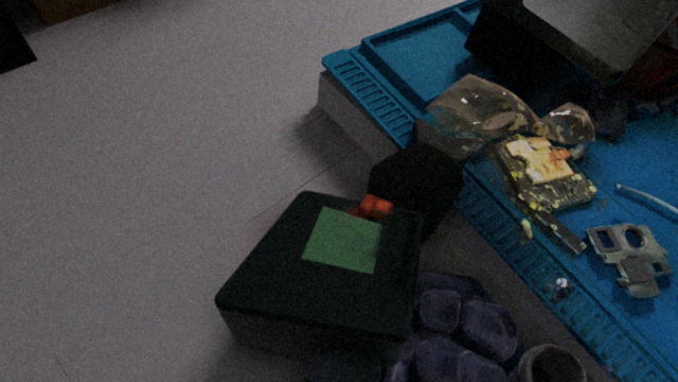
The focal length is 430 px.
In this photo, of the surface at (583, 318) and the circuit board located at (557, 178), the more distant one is the circuit board located at (557, 178).
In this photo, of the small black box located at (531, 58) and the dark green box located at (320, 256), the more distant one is the small black box.
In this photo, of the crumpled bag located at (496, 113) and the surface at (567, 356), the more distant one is the crumpled bag located at (496, 113).
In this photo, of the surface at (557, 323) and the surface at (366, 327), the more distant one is the surface at (557, 323).
